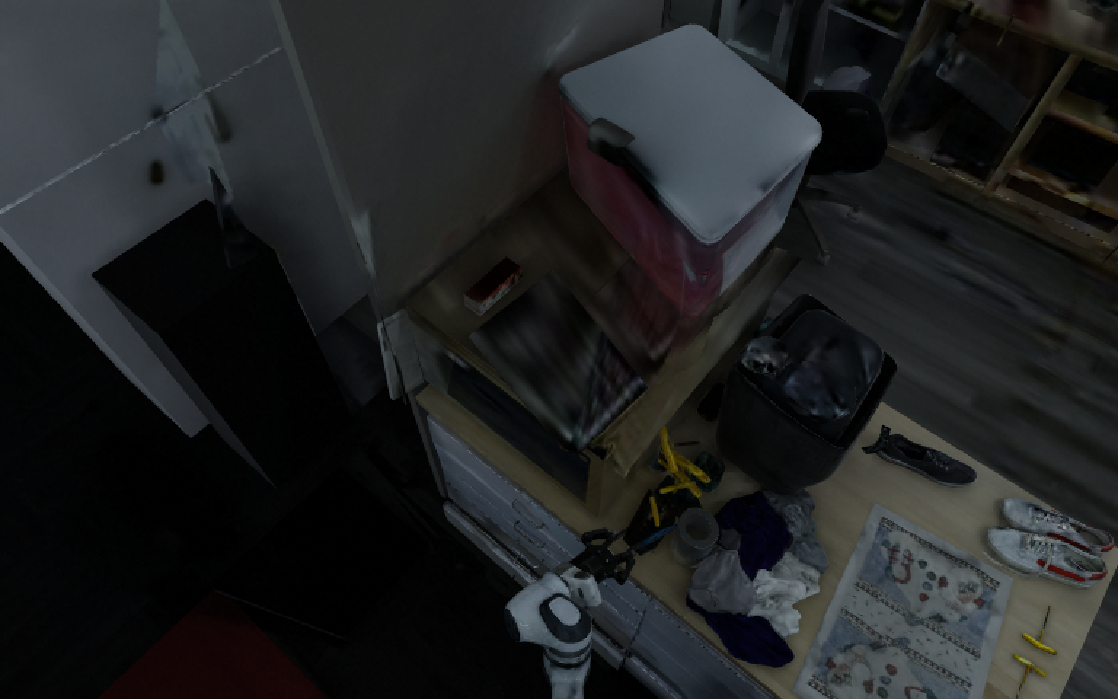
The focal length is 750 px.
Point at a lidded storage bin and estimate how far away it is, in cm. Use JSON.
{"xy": [734, 171], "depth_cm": 160.4}
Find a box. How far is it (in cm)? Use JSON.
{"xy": [626, 300], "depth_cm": 178.6}
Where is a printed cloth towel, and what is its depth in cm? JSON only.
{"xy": [894, 583], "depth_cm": 174.2}
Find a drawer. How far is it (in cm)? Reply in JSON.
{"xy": [462, 471], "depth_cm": 216.4}
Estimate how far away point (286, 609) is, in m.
2.484
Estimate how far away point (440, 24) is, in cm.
142.7
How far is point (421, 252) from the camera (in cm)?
178.7
